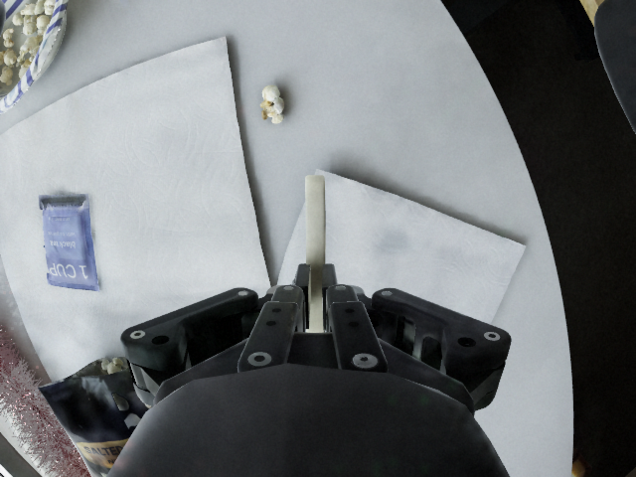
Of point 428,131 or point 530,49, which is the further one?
point 530,49

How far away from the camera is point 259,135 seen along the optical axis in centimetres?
20.9

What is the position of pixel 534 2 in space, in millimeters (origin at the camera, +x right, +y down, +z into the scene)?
(911, -994, 882)

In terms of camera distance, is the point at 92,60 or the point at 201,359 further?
the point at 92,60

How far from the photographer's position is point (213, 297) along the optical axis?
0.121 meters

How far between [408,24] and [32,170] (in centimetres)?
33.1

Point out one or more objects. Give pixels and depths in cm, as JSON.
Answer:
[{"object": "blue sachet", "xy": [79, 270], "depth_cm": 21.7}, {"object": "red tinsel garland", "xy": [65, 454], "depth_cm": 23.9}]

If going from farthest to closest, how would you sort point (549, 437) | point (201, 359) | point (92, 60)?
point (549, 437) → point (92, 60) → point (201, 359)

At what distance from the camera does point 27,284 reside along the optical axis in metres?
0.222

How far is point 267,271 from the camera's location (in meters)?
0.231

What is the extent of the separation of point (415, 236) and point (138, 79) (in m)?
0.235

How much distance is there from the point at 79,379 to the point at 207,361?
0.744ft

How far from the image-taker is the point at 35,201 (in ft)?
0.674

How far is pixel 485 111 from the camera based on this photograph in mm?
209

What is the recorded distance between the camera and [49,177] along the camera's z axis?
203mm

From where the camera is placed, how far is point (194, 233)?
0.218 m

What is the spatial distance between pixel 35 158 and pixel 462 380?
330 mm

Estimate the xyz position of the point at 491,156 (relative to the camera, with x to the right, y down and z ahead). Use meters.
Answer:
(0.133, -0.063, 0.217)
